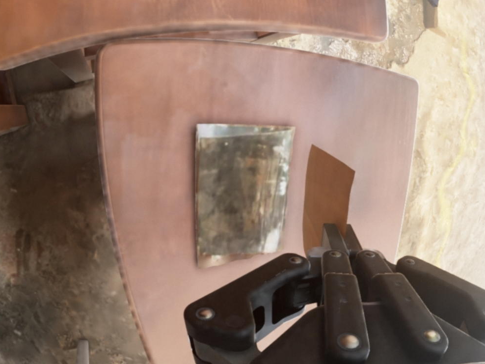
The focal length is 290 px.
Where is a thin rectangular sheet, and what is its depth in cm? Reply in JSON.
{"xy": [224, 195], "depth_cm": 24.9}
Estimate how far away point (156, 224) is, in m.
0.222
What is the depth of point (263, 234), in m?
0.287
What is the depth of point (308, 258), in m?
0.135
